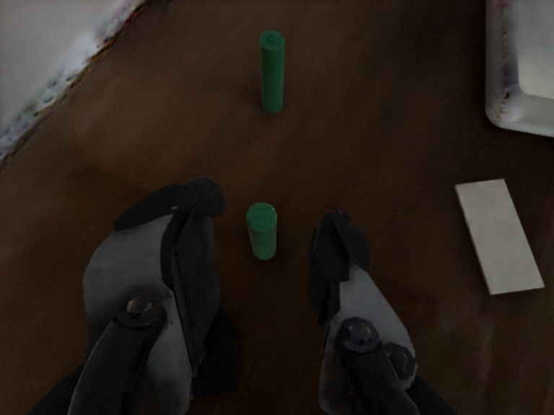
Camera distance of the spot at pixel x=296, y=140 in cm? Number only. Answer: 18.5
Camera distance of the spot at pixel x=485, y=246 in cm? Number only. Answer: 16.5
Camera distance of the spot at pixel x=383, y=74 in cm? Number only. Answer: 20.0
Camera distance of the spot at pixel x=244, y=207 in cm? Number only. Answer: 17.3
